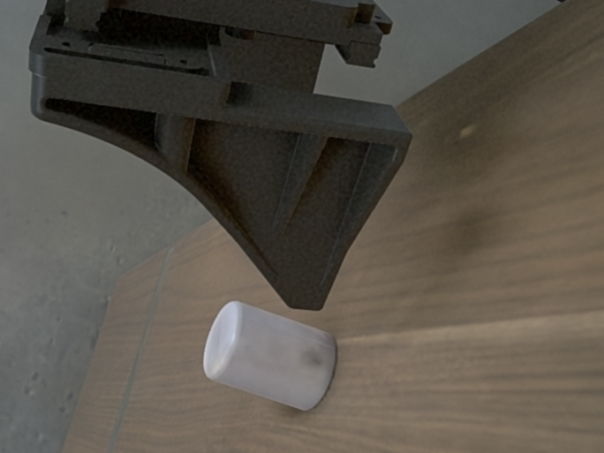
Q: camera to the white bottle cap @ (263, 366) distance pls
Measure in centimetres. A rough figure will do.
A: Approximately 29cm.
Q: please estimate depth for pixel (13, 119)
Measure in centimetres. A rough figure will do.
A: Approximately 83cm.
Q: I need to know which is nearer the camera, pixel (251, 68) or pixel (166, 434).
A: Pixel (251, 68).
Q: What's nearer the camera in this picture, pixel (154, 276) or pixel (368, 202)?
A: Pixel (368, 202).
Q: Let me check the distance from pixel (13, 119) to the white bottle cap @ (263, 366). Measure in centimetres. A rough figure will do.
A: Approximately 64cm.
